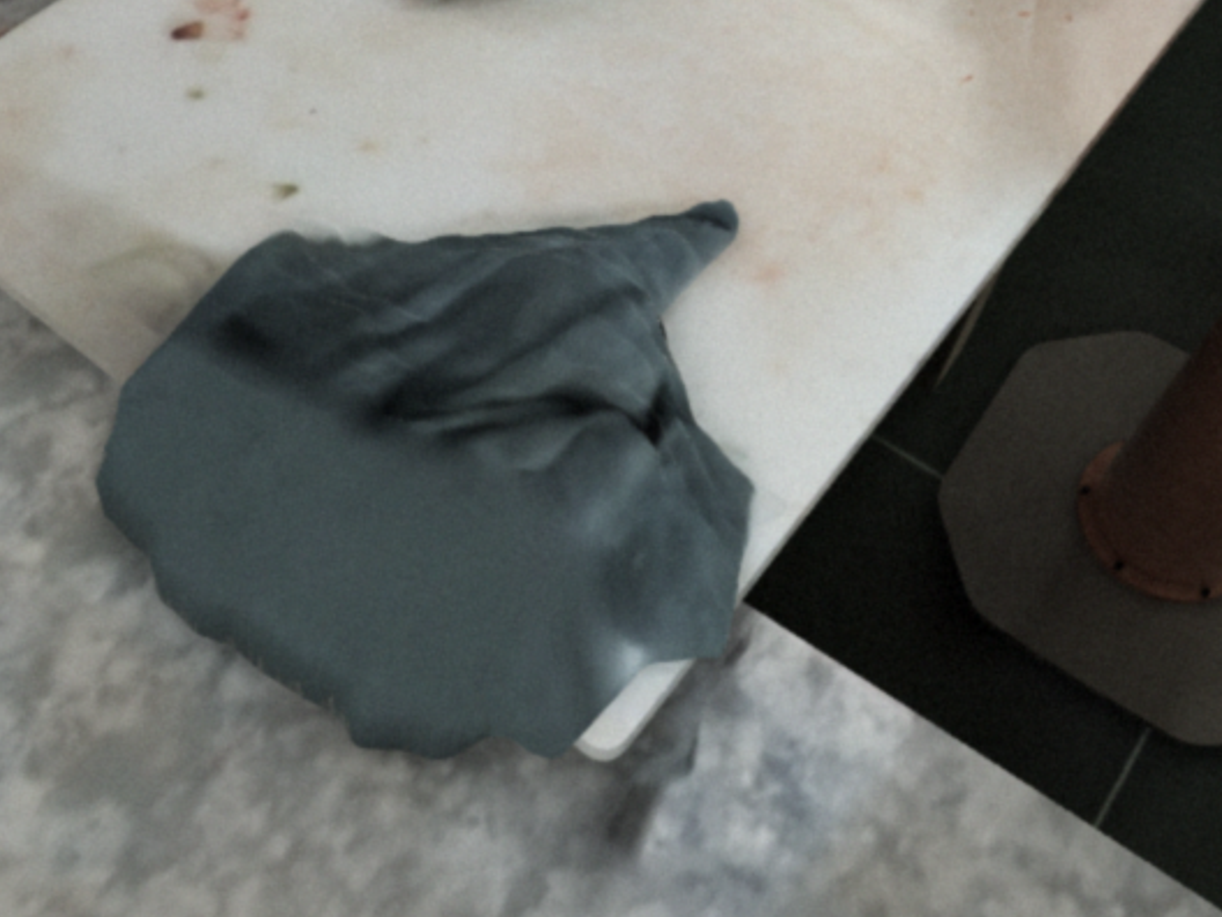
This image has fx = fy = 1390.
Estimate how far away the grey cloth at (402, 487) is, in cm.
63.2
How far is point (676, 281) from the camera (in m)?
0.701
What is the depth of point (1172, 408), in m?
1.432
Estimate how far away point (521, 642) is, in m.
0.586
